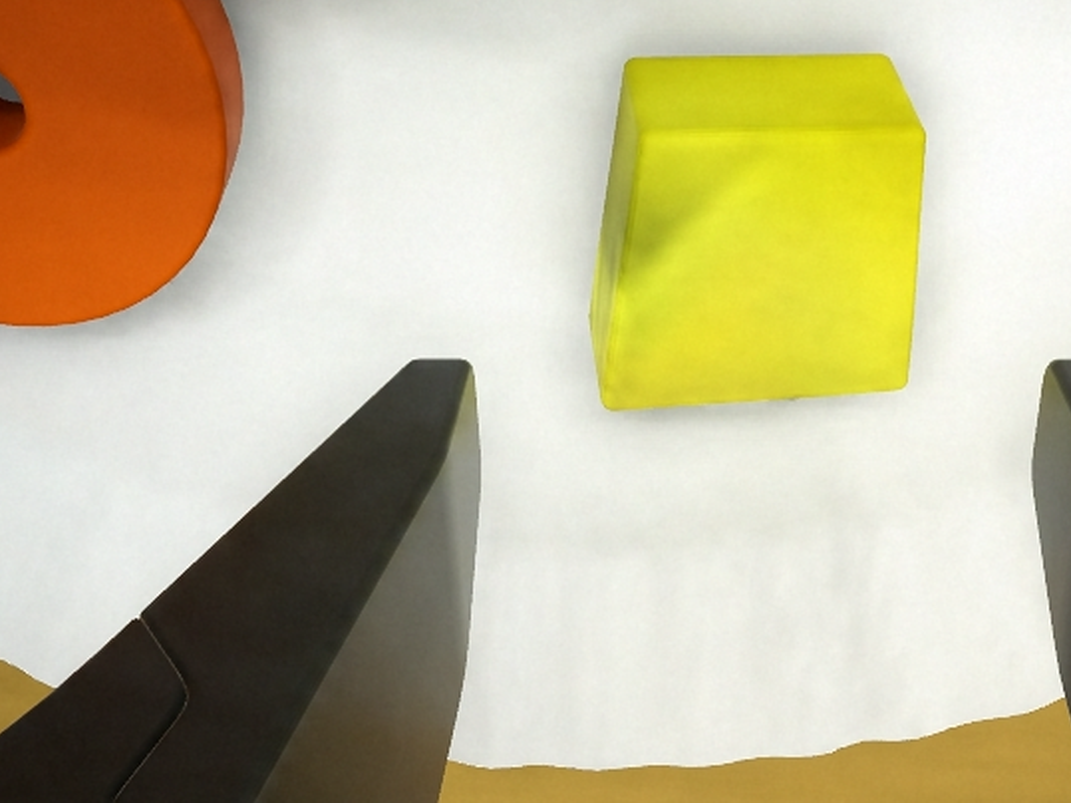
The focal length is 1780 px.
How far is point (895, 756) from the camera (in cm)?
19.2
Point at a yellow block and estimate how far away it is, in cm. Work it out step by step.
Position in the image: (783, 243)
Opposite edges: (757, 55), (757, 401)
Apparent span = 401 − 55 = 346 px
Actual span ≈ 2.8 cm
Depth = focal length × actual span / apparent span = 1780 × 2.8 / 346 = 14.4 cm
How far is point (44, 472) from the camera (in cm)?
15.0
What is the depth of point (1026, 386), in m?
0.153
